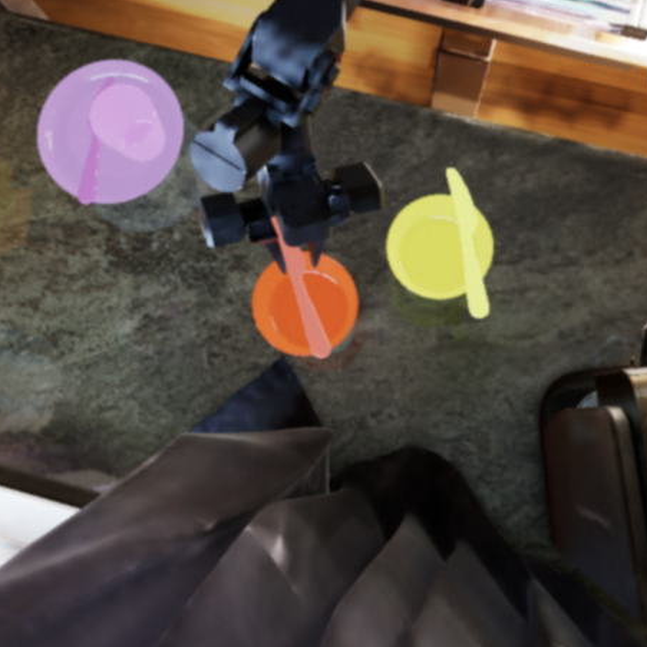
Question: Depth ordering question: the yellow plastic table knife at pixel (471,261) in front of the purple cup at pixel (132,138) relative to the camera? Write 1 for yes and 0 for no.
Answer: 1

Question: How far from the purple cup at pixel (132,138) is the yellow plastic table knife at pixel (471,261) in centimeters?
Answer: ~46.2 centimeters

Question: how far behind the spot at (314,502), depth-wise, is the purple knife at pixel (86,195) in centimeters?
Answer: ~13.8 centimeters

Question: Given the spot at (111,610) and the spot at (375,564), return the one farther from the camera.
Answer: the spot at (375,564)

Question: Which is further off, the spot at (135,492) or the spot at (92,586)?
Answer: the spot at (135,492)

